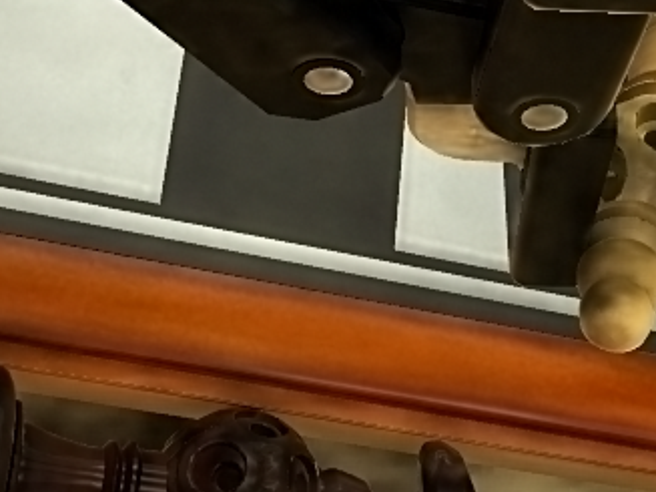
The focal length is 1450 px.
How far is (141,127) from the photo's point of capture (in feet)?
0.782

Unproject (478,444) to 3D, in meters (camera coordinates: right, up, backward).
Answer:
(0.025, -0.033, -0.244)

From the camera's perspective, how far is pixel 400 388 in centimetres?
23.9

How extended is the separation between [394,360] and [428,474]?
0.019 m

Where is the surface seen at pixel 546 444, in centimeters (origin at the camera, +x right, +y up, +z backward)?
(3.7, -3.4, -24.7)

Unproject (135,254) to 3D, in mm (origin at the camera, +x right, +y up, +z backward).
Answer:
(-30, -1, -231)

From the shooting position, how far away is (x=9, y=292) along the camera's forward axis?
0.226 m

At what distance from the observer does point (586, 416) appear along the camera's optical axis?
246 millimetres

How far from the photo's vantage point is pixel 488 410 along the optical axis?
0.795 ft

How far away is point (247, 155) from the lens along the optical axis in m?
0.242

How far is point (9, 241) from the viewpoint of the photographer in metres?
0.227

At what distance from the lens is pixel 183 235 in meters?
0.234

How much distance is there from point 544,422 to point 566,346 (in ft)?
0.044

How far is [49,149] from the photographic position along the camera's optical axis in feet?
0.763
